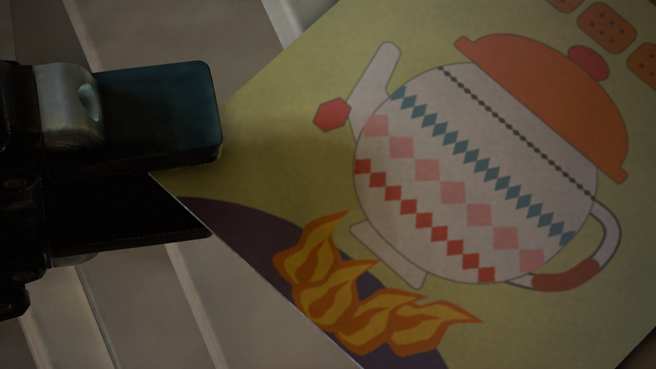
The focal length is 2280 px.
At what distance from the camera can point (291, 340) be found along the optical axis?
31.20 inches

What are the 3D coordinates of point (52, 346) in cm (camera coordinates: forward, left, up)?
(110.2, 13.4, -7.9)

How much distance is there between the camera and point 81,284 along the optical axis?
111.7cm

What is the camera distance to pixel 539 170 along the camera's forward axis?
50.5 centimetres

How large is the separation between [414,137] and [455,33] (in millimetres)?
28

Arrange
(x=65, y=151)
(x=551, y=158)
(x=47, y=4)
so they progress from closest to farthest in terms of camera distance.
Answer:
(x=65, y=151) < (x=551, y=158) < (x=47, y=4)

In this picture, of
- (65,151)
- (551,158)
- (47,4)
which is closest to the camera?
(65,151)

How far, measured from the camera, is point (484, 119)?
51.0 cm

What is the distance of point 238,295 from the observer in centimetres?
79.8

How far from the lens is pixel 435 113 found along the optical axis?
510 mm

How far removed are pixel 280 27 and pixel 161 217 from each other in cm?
5.5

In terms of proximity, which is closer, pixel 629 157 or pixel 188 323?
pixel 629 157

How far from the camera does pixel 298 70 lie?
512mm

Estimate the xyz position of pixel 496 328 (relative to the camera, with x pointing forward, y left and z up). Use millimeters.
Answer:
(488, -36, -31)

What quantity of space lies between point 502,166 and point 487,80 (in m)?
0.022

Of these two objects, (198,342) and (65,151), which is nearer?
(65,151)

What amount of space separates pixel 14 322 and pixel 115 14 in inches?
15.33

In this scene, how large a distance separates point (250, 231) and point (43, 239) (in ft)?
0.165

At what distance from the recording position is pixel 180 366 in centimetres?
109.2

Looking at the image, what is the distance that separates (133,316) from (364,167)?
0.611m

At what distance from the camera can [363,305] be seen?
0.489 metres

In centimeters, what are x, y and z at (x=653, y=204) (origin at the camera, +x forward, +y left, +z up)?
(50.3, -7.2, -0.4)
